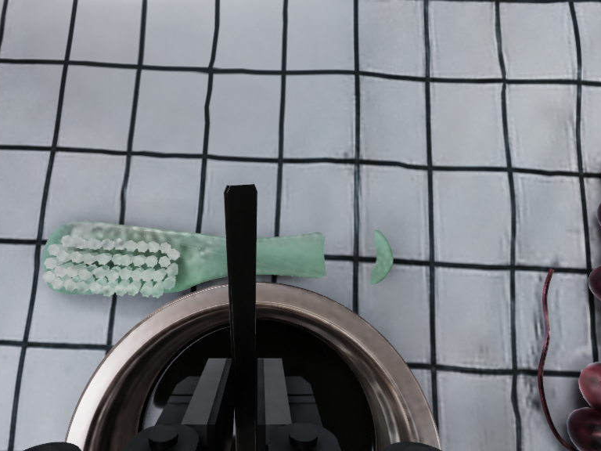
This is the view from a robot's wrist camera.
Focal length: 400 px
Identify the one closer to the camera: the dark spoon @ x=245, y=198 or the surface at x=205, y=263.
Options: the dark spoon @ x=245, y=198 | the surface at x=205, y=263
Answer: the dark spoon @ x=245, y=198
Tell me the distance from the viewpoint to the surface at x=211, y=338.
Options: 9.2 cm | 17.5 cm | 4.8 cm
Answer: 17.5 cm
Compute the depth difference, the green brush @ x=137, y=267 minus the surface at x=253, y=438.
Options: 1.4 cm | 6.6 cm | 0.7 cm | 3.1 cm
Answer: 6.6 cm
What distance separates the surface at x=175, y=392 from the camera?
Options: 9.5 cm | 5.0 cm | 2.6 cm
Answer: 9.5 cm
Calculate the distance from the green brush @ x=137, y=267 to the dark spoon @ x=245, y=198.
Options: 27.5 cm | 17.2 cm | 10.8 cm | 43.8 cm
Answer: 10.8 cm
The surface at x=391, y=395 — depth?
Options: 10.4 cm | 15.0 cm | 7.2 cm
Answer: 15.0 cm
Distance from the surface at x=211, y=338 to the surface at x=391, y=395?
Options: 7.8 cm | 3.9 cm
Answer: 7.8 cm
